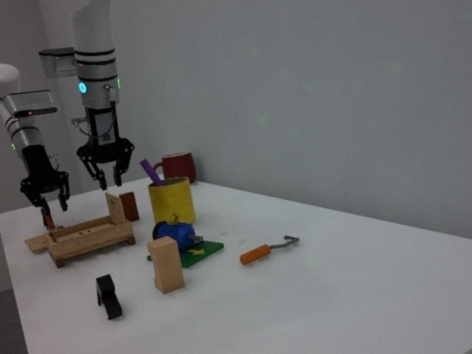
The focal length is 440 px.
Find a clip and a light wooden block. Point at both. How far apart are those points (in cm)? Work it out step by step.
Clip: at (103, 283), depth ≈ 48.2 cm
Light wooden block: at (169, 253), depth ≈ 51.9 cm
Gap in the image plane ≈ 7.2 cm
Depth gap = 51.9 - 48.2 = 3.7 cm
Straight-line distance = √(gap in the image plane² + depth gap²) = √(7.2² + 3.7²) = 8.1 cm
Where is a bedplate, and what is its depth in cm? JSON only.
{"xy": [207, 247], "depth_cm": 63.5}
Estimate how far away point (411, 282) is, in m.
0.454
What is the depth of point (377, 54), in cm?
60.0
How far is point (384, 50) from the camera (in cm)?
58.8
